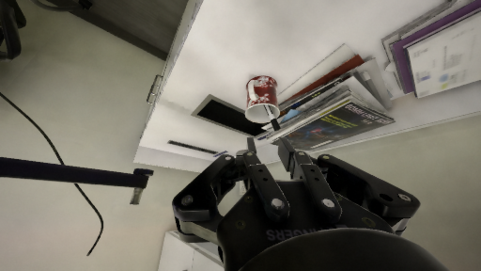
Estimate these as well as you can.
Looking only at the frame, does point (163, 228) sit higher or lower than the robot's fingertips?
lower
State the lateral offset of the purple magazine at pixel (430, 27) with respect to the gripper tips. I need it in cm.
right by 29.9 centimetres
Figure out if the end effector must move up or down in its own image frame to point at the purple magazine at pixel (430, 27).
up
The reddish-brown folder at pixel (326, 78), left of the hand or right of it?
right
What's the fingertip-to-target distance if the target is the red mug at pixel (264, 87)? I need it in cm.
25.2 centimetres
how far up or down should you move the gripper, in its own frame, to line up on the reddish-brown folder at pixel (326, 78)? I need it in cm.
up by 6.3 centimetres
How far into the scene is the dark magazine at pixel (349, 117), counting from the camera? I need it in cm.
37.0 centimetres
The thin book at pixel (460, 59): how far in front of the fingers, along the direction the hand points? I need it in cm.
16.2 centimetres
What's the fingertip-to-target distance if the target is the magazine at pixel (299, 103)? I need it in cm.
31.4 centimetres
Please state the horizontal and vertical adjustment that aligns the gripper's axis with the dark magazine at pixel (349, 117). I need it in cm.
right by 24.0 centimetres / down by 2.3 centimetres
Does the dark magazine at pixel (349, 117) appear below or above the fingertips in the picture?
above
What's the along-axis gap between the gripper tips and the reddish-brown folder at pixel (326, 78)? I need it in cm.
25.0 centimetres
